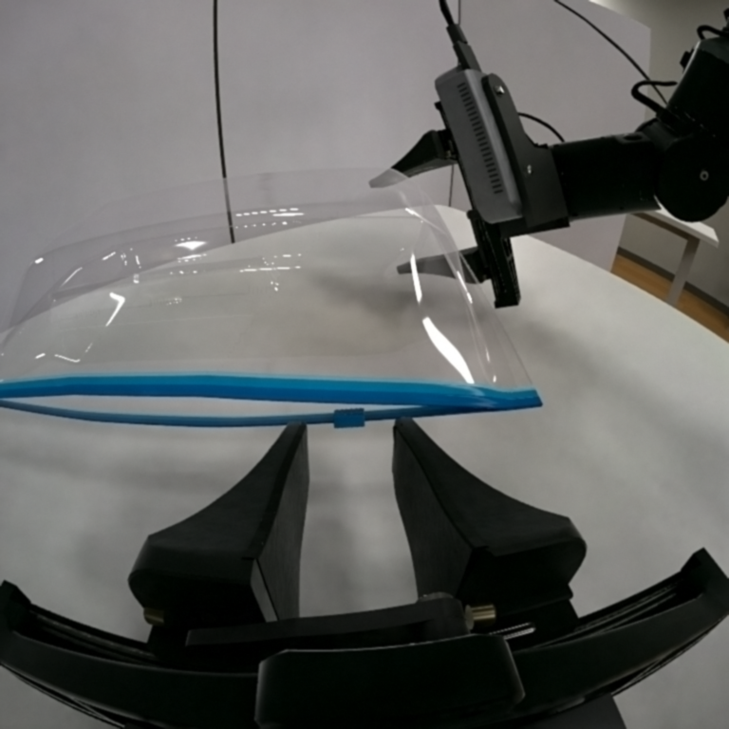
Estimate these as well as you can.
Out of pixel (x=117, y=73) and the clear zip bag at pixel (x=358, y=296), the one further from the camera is pixel (x=117, y=73).
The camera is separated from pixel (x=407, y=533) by 9.7 cm.
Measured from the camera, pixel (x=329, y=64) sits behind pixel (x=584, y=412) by 15.6 cm.
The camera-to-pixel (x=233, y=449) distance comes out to 17.3 cm.
